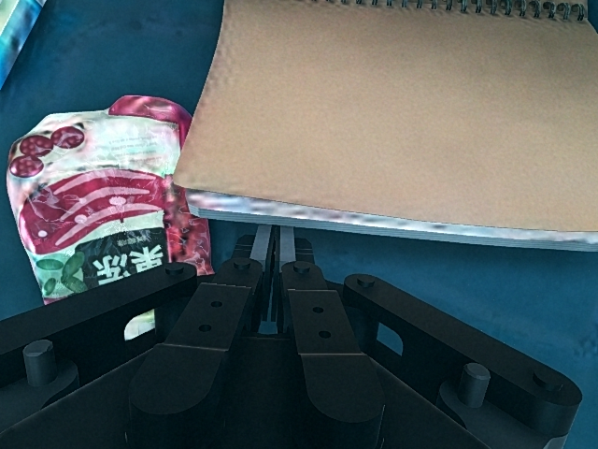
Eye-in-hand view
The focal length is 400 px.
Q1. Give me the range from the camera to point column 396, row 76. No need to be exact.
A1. Approximately 19 cm.

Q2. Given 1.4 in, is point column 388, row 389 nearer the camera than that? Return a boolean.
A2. False

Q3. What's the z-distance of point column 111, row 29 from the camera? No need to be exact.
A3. Approximately 22 cm.

